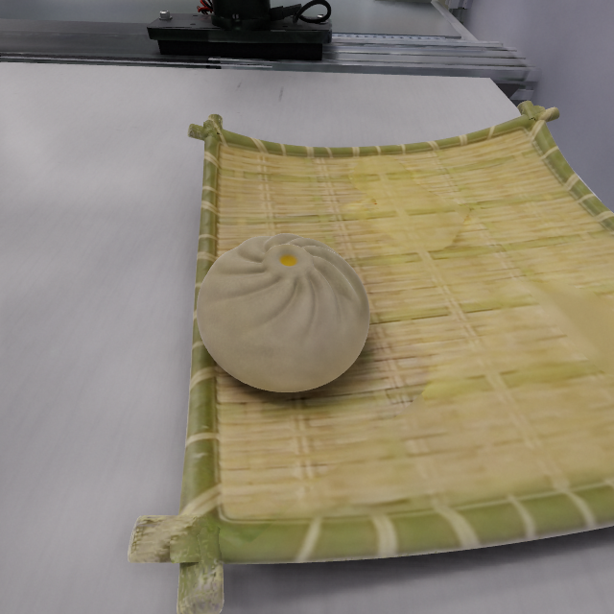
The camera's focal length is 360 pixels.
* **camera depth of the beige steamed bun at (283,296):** 10.2 cm
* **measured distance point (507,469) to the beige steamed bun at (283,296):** 8.1 cm
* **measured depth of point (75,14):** 50.7 cm
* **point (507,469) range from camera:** 10.4 cm
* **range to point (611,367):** 12.8 cm
